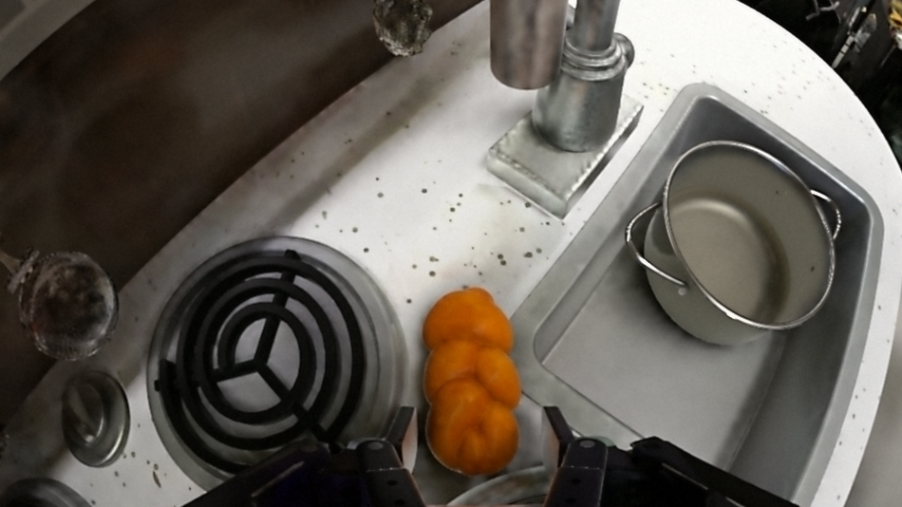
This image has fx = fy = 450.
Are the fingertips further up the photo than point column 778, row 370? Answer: no
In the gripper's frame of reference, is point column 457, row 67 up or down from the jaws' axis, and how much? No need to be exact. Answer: up 8 inches
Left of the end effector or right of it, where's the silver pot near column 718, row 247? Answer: right
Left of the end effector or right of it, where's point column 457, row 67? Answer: left
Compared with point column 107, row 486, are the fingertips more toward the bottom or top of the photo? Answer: top
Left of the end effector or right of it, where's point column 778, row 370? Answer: right
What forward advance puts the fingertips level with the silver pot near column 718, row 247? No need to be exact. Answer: 5 inches
